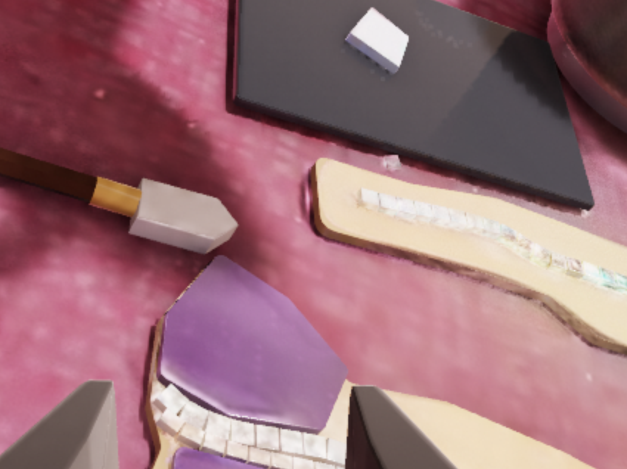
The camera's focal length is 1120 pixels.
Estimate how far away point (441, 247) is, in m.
0.31
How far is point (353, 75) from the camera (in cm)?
34.1
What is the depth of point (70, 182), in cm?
26.7
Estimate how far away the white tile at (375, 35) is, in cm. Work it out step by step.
True size: about 1.7 cm
Edges: (358, 23), (402, 55)
Apparent size = sqrt((402 - 358)^2 + (55 - 23)^2) = 54 px
Distance = focal length * true size / apparent size = 1120 * 1.7 / 54 = 35.3 cm
